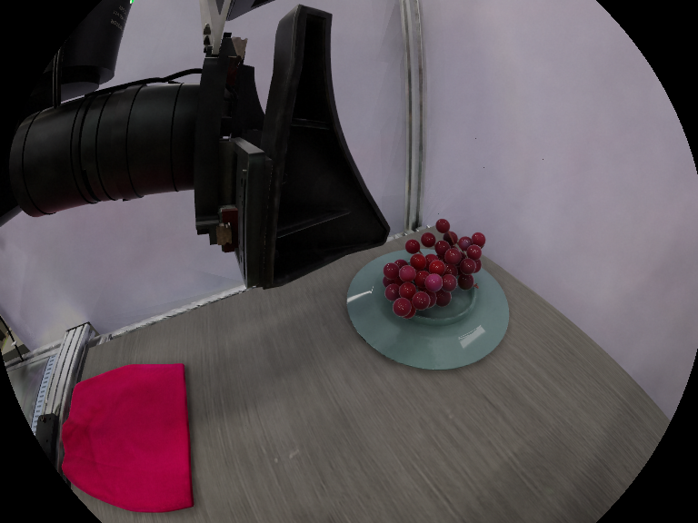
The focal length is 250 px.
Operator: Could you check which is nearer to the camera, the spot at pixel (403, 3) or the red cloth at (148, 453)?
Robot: The red cloth at (148, 453).
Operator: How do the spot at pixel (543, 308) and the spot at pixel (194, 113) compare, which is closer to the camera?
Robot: The spot at pixel (194, 113).
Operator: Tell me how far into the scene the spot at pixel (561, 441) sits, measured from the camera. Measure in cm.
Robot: 12.9 cm.
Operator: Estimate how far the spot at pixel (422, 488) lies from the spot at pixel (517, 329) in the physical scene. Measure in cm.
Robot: 21.5 cm.
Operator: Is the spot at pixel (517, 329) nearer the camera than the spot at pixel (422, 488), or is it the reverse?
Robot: The spot at pixel (422, 488).
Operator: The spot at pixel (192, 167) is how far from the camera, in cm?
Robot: 8.8 cm.
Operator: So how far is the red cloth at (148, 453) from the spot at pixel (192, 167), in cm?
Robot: 28.0 cm.
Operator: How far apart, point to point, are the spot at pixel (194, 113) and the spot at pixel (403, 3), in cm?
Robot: 44.7 cm.
